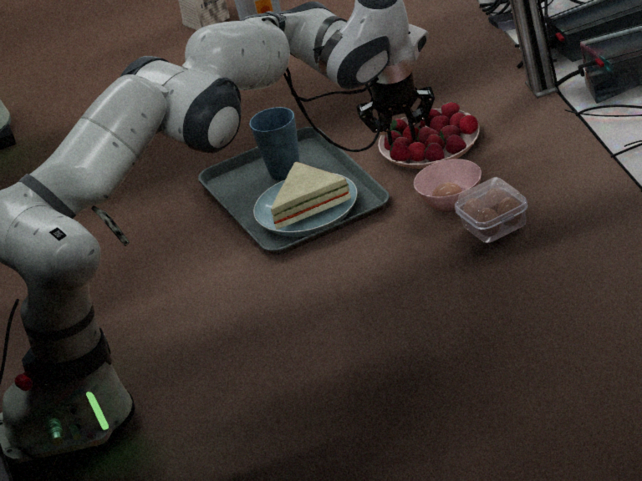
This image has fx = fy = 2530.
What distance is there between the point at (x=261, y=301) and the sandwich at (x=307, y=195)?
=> 0.23 m
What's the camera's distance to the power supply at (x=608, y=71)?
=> 4.56 m
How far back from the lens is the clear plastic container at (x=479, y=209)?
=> 4.20 m
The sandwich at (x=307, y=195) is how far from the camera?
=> 4.35 m
